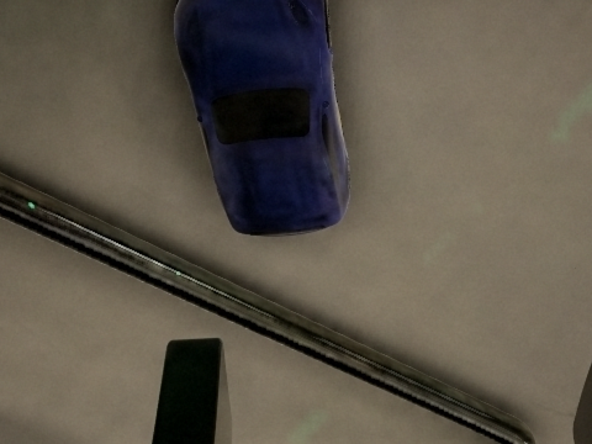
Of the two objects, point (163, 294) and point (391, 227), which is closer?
point (391, 227)

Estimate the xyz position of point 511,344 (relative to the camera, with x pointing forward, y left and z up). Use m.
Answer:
(0.275, -0.069, -0.040)

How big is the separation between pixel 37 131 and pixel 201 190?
44 mm

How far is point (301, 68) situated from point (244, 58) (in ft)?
0.040

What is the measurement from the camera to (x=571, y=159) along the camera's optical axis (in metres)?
0.220

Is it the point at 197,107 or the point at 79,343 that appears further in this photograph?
the point at 79,343

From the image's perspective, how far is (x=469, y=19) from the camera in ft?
0.629

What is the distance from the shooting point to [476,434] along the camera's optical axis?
314 mm

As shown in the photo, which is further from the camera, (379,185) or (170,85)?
(379,185)

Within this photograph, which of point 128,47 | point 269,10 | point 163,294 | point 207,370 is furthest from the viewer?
point 163,294

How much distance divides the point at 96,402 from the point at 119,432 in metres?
0.020

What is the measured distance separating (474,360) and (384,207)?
77 mm

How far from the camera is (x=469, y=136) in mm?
215

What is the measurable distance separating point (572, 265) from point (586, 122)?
53 mm

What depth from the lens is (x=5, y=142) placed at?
21.9 cm

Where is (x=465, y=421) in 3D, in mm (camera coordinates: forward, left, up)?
(287, -57, -67)

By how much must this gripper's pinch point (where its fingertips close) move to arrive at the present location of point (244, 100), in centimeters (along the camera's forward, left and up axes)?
(6.4, 2.6, 4.6)

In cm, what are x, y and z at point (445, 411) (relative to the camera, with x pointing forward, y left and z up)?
(28.3, -5.0, -6.3)

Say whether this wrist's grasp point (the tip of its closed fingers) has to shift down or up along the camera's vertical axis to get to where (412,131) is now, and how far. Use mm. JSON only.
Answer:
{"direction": "up", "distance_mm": 43}

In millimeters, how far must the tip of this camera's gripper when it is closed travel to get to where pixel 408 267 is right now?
130

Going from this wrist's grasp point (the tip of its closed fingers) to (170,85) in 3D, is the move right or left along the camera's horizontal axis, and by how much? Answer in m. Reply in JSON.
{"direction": "left", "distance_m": 0.045}

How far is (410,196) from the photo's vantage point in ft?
0.756

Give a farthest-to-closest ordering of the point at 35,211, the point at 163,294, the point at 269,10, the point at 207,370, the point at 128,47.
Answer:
the point at 163,294 → the point at 35,211 → the point at 128,47 → the point at 269,10 → the point at 207,370

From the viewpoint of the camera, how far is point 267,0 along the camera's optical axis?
174mm

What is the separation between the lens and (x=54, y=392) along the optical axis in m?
0.298

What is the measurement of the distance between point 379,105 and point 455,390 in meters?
0.119

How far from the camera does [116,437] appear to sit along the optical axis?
0.318 metres
